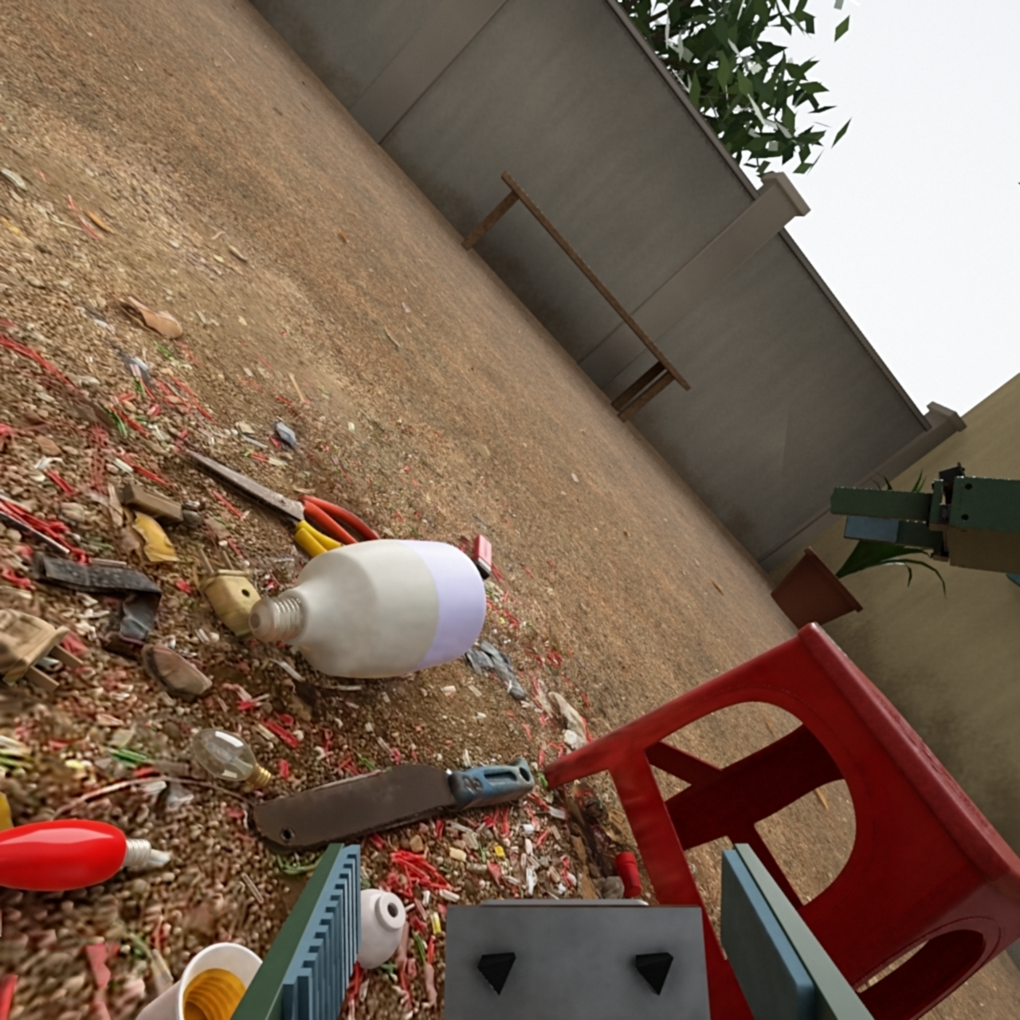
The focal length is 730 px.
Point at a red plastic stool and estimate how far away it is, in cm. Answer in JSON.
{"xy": [893, 887], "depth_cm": 43.5}
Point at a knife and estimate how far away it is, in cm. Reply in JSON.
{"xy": [374, 802], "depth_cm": 43.0}
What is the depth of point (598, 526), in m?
1.584
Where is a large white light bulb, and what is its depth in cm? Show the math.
Position in the image: (343, 618)
Opposite edges: (367, 541), (367, 678)
Apparent size = 678 - 541 = 137 px
Actual size ~ 8.8 cm
Depth = focal length * actual size / apparent size = 730 * 8.8 / 137 = 46.9 cm
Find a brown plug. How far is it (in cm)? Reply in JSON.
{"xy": [29, 633], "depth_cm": 32.4}
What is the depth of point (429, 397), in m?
1.212
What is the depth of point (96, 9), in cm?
124.2
